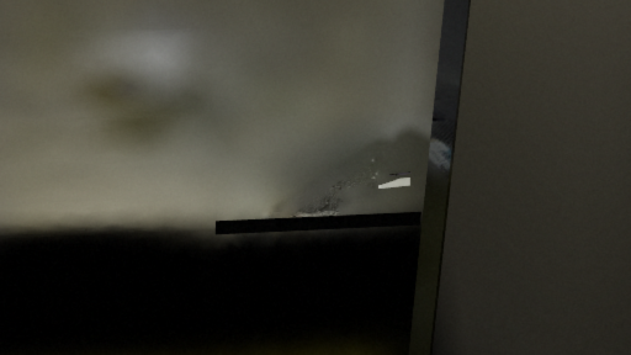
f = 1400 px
The point at (x=404, y=183) appears at a camera distance of 9.5 feet.
